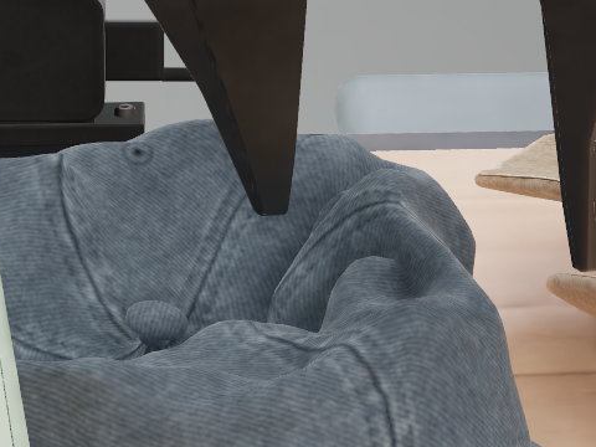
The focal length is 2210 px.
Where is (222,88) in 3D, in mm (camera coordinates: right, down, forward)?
(-16, -29, 481)

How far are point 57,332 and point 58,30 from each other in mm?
270

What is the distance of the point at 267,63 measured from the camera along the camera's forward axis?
19.58 inches

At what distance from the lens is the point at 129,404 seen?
17.26 inches

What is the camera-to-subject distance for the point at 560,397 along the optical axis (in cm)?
60.0

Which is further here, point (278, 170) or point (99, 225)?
point (99, 225)

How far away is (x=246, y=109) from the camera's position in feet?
1.61

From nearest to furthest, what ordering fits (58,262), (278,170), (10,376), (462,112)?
(10,376) → (278,170) → (58,262) → (462,112)

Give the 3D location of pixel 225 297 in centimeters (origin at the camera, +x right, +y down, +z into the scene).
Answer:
(-1.8, 1.9, 55.6)

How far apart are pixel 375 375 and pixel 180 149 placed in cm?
15.1

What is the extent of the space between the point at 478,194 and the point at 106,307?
230 millimetres

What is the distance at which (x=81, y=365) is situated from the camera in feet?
1.45

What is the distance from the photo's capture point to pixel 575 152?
447mm

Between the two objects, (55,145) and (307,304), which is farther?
(55,145)

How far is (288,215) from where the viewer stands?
564 millimetres

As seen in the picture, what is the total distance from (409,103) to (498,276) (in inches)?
58.26

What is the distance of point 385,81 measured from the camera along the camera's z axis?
2.22 metres

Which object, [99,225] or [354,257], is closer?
[354,257]

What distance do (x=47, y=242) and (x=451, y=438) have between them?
0.14 m

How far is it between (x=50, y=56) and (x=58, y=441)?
1.198ft

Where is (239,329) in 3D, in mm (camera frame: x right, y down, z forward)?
(-13, 23, 479)

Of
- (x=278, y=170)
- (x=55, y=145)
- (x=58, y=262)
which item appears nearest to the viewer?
(x=278, y=170)

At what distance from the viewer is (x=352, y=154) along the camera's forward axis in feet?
1.87
